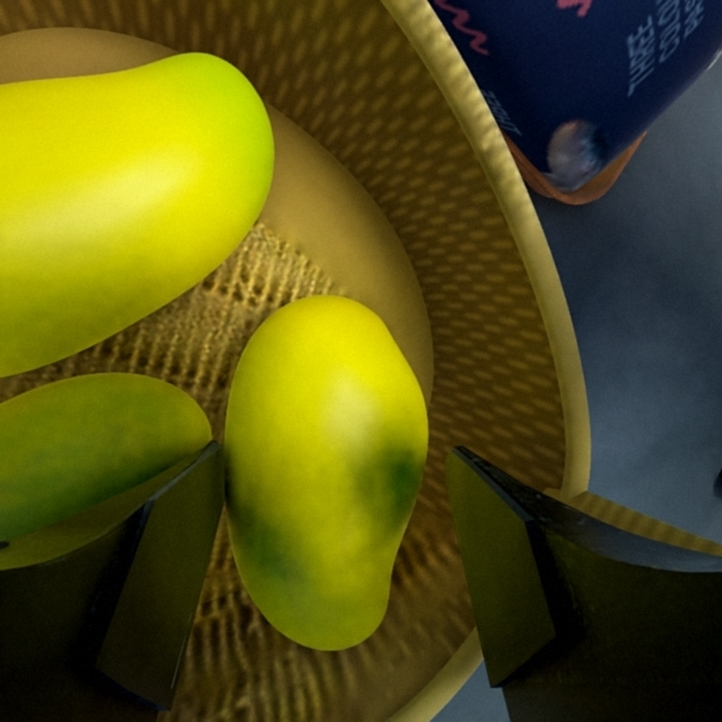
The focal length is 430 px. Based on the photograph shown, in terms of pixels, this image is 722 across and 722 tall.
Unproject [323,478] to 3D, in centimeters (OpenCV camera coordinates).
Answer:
(-1.0, 3.2, 11.7)

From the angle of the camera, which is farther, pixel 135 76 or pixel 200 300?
pixel 200 300

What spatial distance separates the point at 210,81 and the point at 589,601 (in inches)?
5.43

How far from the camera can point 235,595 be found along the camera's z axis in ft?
0.579

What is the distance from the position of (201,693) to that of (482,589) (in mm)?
109

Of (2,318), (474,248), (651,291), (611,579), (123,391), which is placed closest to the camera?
(611,579)

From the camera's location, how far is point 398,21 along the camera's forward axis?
3.68 inches

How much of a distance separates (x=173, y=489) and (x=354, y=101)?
123mm

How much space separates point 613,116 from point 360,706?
0.727ft

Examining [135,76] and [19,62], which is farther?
[19,62]

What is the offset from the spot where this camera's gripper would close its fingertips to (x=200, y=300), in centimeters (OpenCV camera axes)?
(-5.0, -4.8, 1.6)

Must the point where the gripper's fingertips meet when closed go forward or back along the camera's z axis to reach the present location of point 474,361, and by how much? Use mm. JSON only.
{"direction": "forward", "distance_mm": 34}

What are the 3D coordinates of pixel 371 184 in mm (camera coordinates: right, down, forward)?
(4, -69, 167)

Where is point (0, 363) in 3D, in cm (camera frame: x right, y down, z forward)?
(-8.5, 0.1, 10.2)

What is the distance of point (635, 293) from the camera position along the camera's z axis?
23.8cm

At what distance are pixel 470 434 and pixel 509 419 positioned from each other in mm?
23

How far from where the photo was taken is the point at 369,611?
136 mm

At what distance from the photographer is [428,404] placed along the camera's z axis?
0.196 meters

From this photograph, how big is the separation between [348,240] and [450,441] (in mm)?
95

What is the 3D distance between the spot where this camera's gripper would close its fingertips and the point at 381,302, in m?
0.067

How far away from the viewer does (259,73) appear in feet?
0.471

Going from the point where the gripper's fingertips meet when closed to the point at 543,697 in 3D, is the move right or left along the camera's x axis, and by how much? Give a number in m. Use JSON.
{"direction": "right", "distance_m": 0.044}

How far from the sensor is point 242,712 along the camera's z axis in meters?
0.142

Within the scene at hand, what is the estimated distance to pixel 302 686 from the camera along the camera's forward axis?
0.147 metres

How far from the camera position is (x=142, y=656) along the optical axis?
8.5 cm

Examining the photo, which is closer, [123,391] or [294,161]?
[123,391]

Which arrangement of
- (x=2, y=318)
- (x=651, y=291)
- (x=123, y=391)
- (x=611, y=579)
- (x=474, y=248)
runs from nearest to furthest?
(x=611, y=579) → (x=2, y=318) → (x=123, y=391) → (x=474, y=248) → (x=651, y=291)
